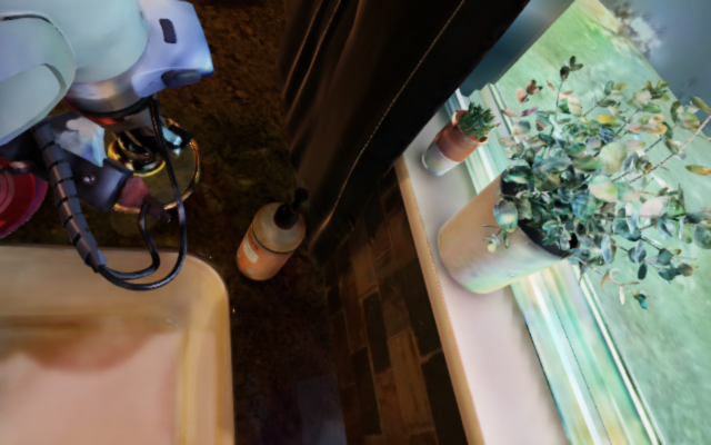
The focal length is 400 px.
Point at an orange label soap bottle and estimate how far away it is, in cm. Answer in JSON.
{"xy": [268, 247], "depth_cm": 50.0}
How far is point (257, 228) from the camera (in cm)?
49.6
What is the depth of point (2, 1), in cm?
19.4
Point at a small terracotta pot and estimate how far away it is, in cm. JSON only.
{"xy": [443, 154], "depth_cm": 42.0}
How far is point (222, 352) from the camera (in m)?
0.547
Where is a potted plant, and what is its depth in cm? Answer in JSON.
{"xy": [492, 241], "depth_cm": 28.9}
